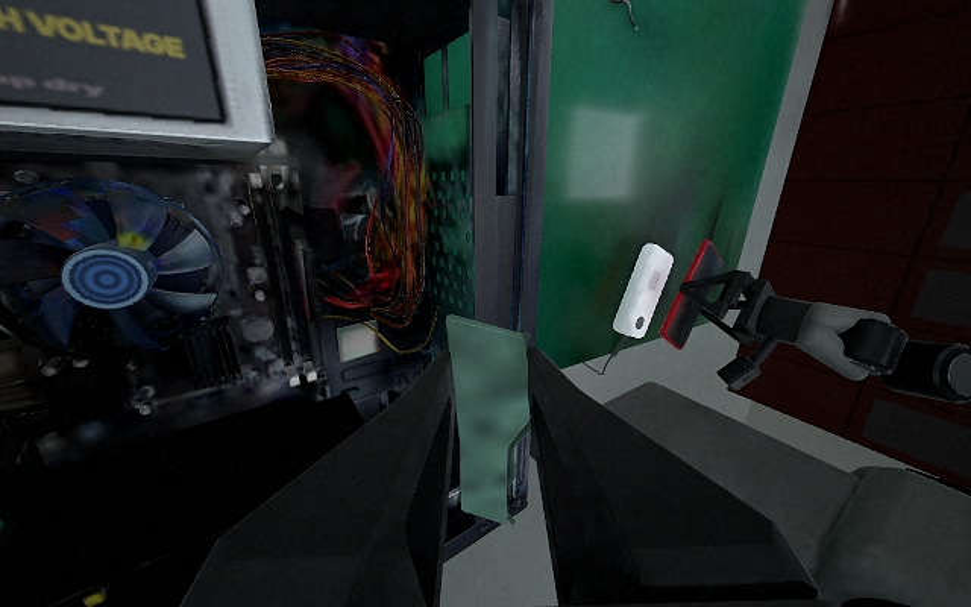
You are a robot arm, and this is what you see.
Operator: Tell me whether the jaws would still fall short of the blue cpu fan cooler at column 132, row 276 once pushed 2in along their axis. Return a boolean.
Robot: true
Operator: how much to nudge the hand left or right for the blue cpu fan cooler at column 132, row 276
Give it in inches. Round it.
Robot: 7in left
